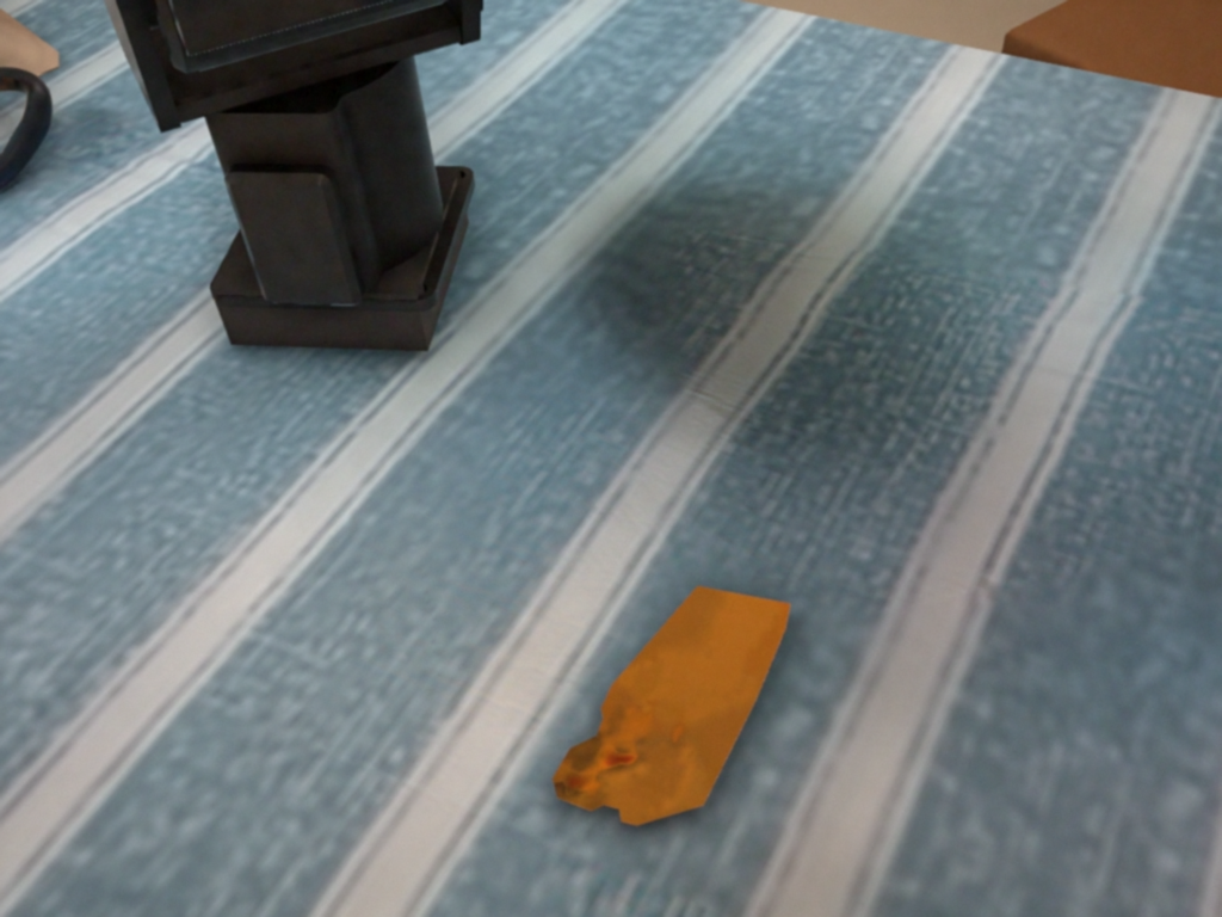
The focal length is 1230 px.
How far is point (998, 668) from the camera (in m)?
0.268
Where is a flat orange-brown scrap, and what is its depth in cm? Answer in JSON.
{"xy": [667, 699], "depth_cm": 26.3}
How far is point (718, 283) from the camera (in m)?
0.365
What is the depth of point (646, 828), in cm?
24.7
